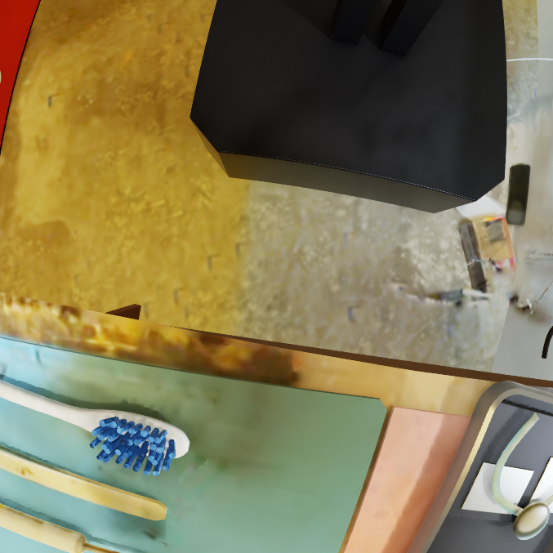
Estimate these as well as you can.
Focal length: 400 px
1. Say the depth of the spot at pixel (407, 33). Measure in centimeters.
60.2 cm
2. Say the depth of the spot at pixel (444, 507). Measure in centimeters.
10.4 cm
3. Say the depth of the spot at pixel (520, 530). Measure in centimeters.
10.1 cm
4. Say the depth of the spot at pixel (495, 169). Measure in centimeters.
69.3 cm
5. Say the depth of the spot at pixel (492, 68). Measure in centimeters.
68.8 cm
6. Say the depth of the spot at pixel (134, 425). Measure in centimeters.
10.1 cm
